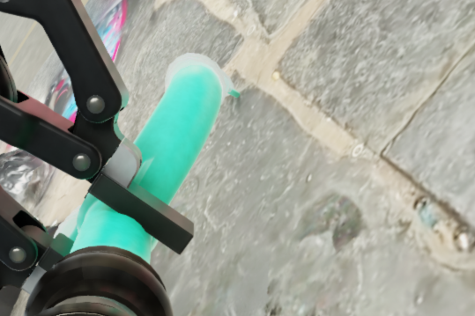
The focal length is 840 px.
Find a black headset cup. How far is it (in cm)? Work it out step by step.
Pixel: (148, 296)
Edges: (38, 281), (173, 313)
Apparent size = √((173 − 38)² + (313 − 281)²) = 139 px
Real size ≈ 3.5 cm
Depth = focal length × real size ÷ apparent size = 840 × 3.5 ÷ 139 = 21.2 cm
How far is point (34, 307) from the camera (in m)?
0.208
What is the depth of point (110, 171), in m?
0.279
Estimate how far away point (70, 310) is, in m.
0.171
